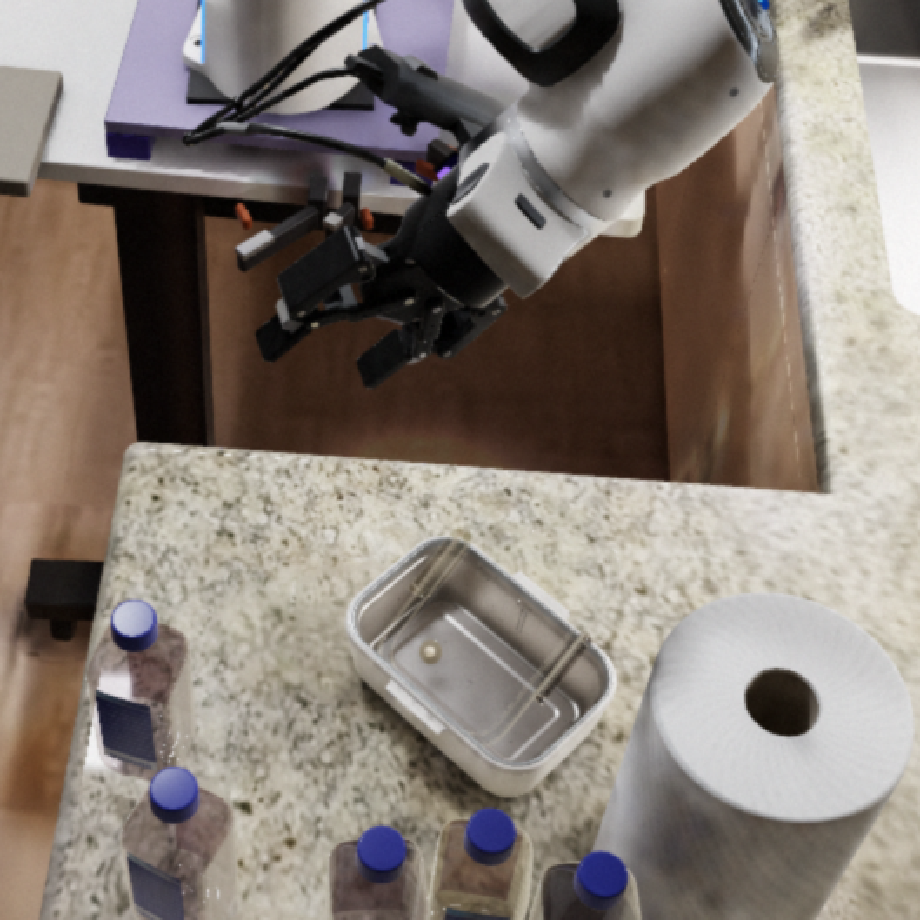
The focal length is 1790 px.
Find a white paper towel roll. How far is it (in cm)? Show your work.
Location: (800, 771)
Endpoints: (633, 728), (881, 811)
Span in pixels = sqrt((881 - 633)**2 + (811 - 728)**2) = 262 px
Real span ~ 14.4 cm
Depth = focal length * real span / span in pixels = 1790 * 14.4 / 262 = 98.4 cm
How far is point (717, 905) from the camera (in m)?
1.069
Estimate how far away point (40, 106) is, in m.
1.654
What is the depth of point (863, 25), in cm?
196.2
